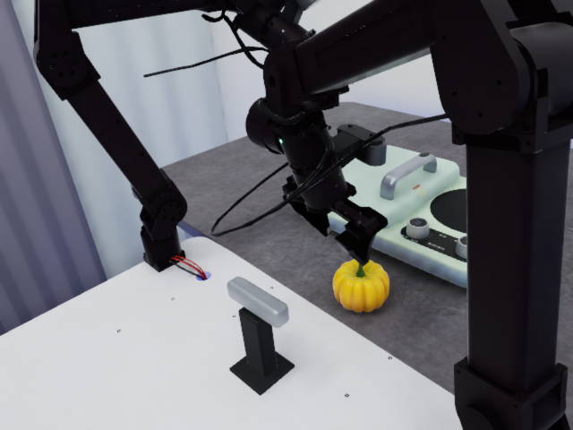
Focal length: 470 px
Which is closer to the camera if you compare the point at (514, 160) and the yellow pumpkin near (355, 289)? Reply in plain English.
When the point at (514, 160) and the yellow pumpkin near (355, 289) are compared by distance to the camera, the closer is the point at (514, 160).
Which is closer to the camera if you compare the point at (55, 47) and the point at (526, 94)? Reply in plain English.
When the point at (55, 47) and the point at (526, 94) are compared by distance to the camera, the closer is the point at (526, 94).
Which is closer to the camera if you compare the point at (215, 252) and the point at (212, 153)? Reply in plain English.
When the point at (215, 252) and the point at (212, 153) are compared by distance to the camera, the closer is the point at (215, 252).
